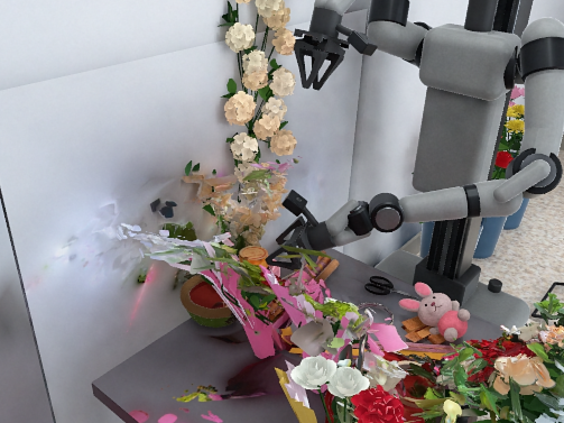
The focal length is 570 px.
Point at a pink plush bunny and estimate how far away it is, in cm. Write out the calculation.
Pixel: (444, 310)
Opposite edges: (425, 324), (449, 297)
Size in pixels = √((449 - 425)² + (324 - 297)²) = 36 px
Real size ≈ 7.1 cm
Distance from the camera = focal length × real size / size in pixels = 570 × 7.1 / 36 = 112.4 cm
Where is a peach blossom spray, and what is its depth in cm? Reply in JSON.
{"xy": [247, 175], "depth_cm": 115.4}
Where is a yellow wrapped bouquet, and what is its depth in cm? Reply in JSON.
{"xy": [376, 417], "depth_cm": 67.8}
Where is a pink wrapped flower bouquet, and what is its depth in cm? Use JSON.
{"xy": [237, 279], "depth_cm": 93.0}
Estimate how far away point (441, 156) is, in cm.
138.8
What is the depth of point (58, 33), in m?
0.815
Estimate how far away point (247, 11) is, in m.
1.093
